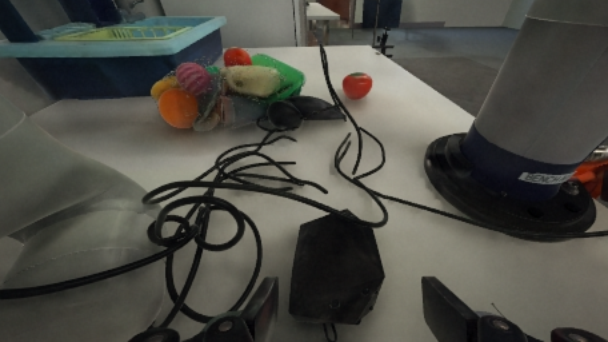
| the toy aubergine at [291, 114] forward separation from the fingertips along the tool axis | 174 millimeters |
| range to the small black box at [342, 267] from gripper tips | 15 millimeters |
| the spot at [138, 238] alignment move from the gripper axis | 133 millimeters left, 22 millimeters up |
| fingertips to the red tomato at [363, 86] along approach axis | 256 millimeters |
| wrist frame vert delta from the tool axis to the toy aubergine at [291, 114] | 155 millimeters up |
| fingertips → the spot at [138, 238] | 136 millimeters |
